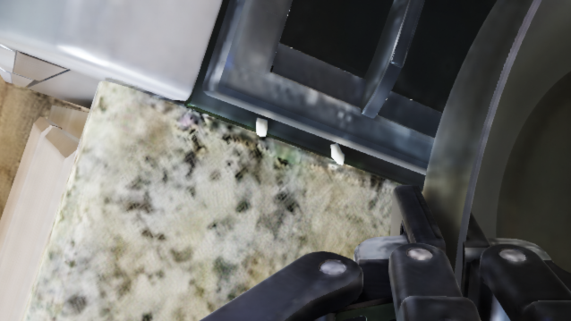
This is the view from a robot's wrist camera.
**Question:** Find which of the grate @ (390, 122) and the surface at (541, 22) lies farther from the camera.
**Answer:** the grate @ (390, 122)

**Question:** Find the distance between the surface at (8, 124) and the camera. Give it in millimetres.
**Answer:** approx. 1047mm

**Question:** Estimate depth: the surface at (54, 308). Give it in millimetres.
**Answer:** approx. 223mm

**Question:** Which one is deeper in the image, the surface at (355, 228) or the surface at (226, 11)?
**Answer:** the surface at (355, 228)

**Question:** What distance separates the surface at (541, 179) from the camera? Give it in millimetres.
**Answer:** approx. 226mm

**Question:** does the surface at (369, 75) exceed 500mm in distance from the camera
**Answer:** no

